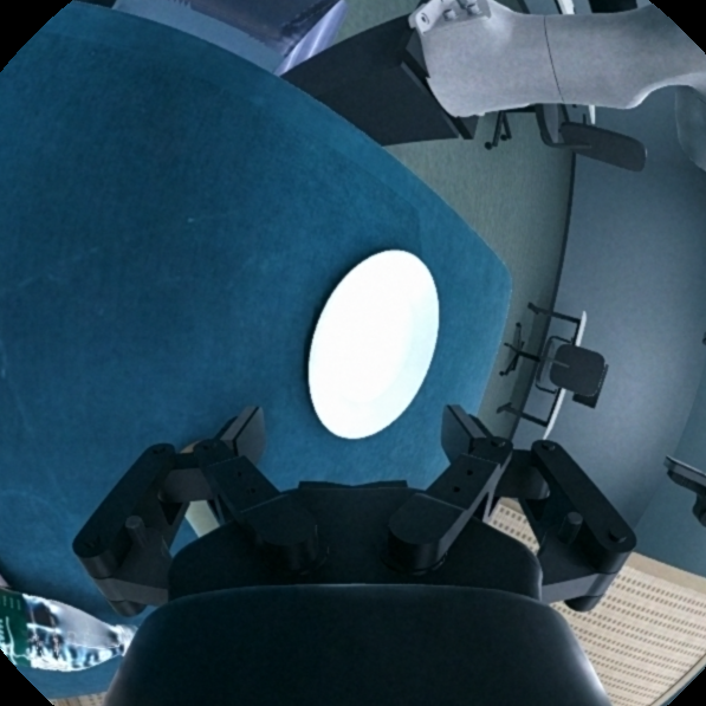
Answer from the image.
Q: Now determine: the spot at pixel x=370, y=161 or the spot at pixel x=564, y=453, which is farther from the camera?
(A) the spot at pixel x=564, y=453 (B) the spot at pixel x=370, y=161
A: B
Q: Report the depth value at the white plate at x=355, y=328.
(A) 12 inches (B) 17 inches
A: A
Q: How far are the spot at pixel x=419, y=219 and the white plate at x=355, y=328 from each other?
(A) 9 inches (B) 15 inches (C) 6 inches
A: C
Q: Determine whether the spot at pixel x=20, y=302 is positioned at a distance of less than 3 inches from the camera.
(A) No (B) Yes
A: A
